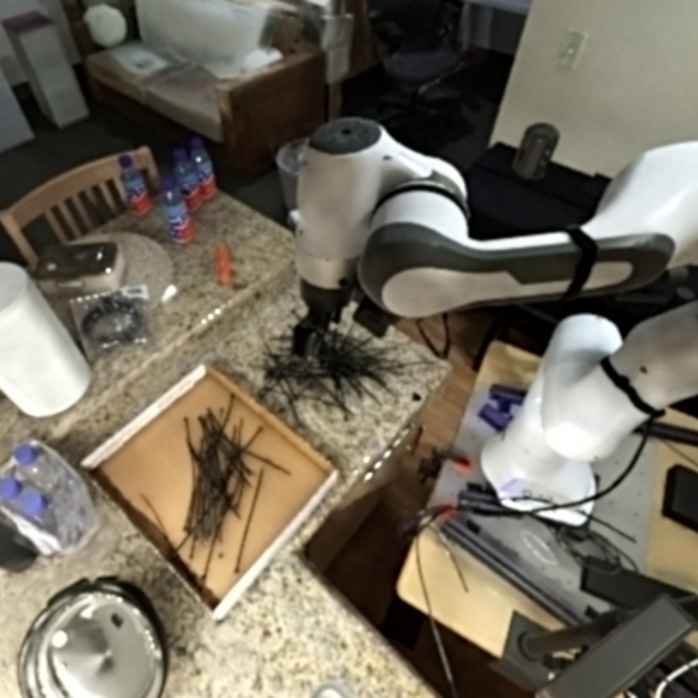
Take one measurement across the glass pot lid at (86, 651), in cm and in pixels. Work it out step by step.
True size ~ 21.7 cm
Edge pixels: (20, 651), (170, 651)
Apparent size = 170 - 20 = 150 px
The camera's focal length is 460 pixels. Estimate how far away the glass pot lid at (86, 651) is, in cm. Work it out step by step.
Depth = focal length * true size / apparent size = 460 * 21.7 / 150 = 66.5 cm
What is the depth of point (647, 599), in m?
0.846
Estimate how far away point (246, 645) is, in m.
0.766
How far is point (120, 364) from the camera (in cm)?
99.5
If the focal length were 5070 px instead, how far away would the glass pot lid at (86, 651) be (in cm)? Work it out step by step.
Depth = focal length * true size / apparent size = 5070 * 21.7 / 150 = 733.5 cm
